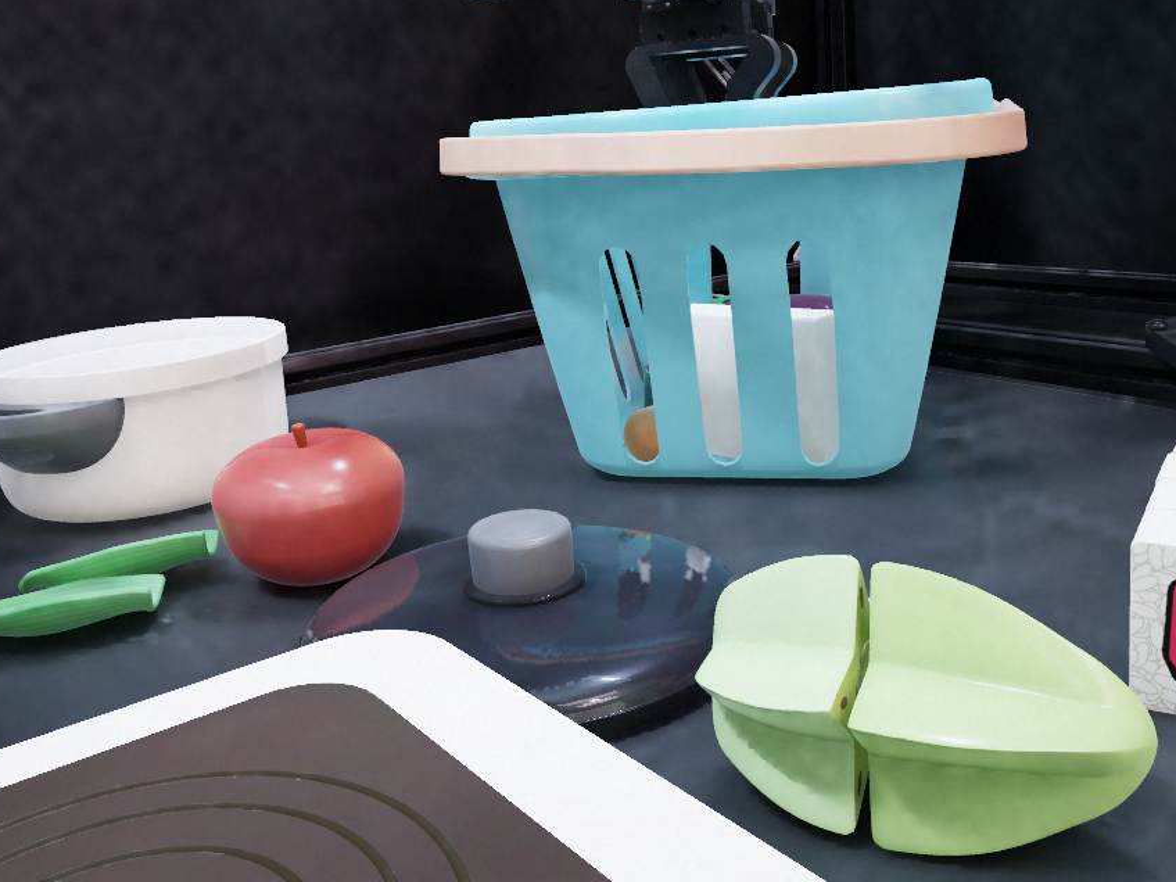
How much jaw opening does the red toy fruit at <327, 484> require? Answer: 5.4 cm or so.
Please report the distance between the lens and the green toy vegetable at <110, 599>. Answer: The camera is 30.9 cm from the green toy vegetable at <110, 599>.
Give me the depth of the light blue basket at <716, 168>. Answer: Estimated at 32.4 cm.
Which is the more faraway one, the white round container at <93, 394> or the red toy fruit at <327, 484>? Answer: The white round container.
